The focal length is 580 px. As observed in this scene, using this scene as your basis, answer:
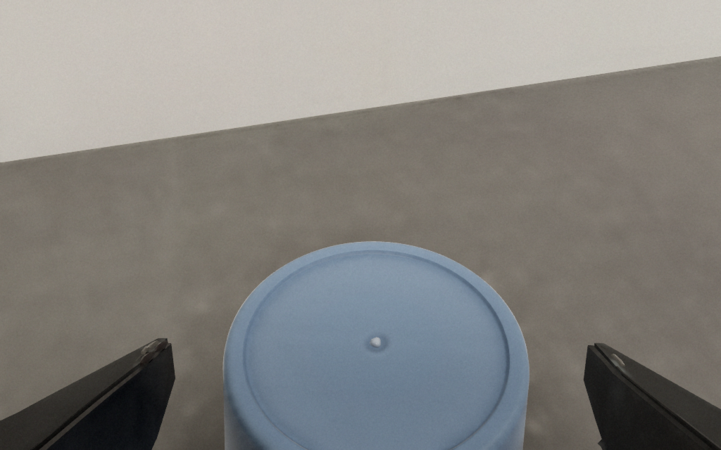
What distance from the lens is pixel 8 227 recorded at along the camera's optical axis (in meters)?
0.357

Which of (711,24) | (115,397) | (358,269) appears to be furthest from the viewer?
(711,24)

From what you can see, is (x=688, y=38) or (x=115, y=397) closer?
(x=115, y=397)

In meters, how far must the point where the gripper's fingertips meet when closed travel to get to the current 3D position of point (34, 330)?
0.244

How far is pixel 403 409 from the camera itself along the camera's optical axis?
3.90 inches

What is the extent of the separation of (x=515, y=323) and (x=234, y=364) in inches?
2.12

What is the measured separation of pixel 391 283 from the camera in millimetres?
121

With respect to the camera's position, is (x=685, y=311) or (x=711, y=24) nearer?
(x=685, y=311)

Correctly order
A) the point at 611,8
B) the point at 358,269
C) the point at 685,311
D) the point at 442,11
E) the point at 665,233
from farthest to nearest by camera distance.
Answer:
the point at 611,8 > the point at 442,11 > the point at 665,233 > the point at 685,311 > the point at 358,269

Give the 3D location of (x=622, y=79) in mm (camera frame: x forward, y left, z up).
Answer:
(492, -221, 123)

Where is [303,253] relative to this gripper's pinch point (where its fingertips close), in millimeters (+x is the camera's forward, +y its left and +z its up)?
(212, 38, 14)

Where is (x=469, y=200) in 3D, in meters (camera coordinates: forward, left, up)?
(0.375, -0.070, 0.016)

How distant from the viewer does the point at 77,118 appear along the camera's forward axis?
1.347 ft

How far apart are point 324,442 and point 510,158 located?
0.343 meters

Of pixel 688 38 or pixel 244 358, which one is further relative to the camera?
pixel 688 38

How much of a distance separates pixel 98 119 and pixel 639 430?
40.7 cm

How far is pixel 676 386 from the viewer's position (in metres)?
0.103

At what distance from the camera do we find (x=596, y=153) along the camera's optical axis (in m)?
0.413

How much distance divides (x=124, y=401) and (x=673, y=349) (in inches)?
10.65

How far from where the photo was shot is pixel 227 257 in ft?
1.106

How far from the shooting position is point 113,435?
0.101 m

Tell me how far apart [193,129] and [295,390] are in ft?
1.220

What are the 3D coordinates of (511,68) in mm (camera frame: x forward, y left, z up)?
(486, -126, 131)

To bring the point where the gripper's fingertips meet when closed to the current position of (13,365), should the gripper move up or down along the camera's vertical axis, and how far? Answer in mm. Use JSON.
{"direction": "down", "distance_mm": 38}

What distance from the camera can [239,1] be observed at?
1.280ft

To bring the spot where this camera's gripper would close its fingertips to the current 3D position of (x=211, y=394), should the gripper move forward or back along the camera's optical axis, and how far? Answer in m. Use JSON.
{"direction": "forward", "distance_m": 0.143}
